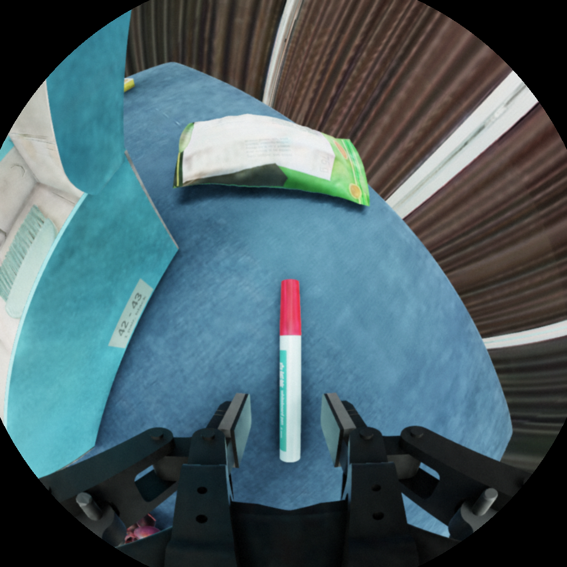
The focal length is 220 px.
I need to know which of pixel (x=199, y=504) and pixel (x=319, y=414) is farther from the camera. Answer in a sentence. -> In terms of distance to the camera, between pixel (x=199, y=504) and pixel (x=319, y=414) the larger belongs to pixel (x=319, y=414).
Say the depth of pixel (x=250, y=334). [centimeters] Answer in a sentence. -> Relative to the camera, pixel (x=250, y=334) sits at a depth of 16 centimeters.
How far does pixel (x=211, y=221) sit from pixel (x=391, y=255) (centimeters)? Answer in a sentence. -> In the real scene, pixel (x=391, y=255) and pixel (x=211, y=221) are separated by 18 centimeters, point to point.
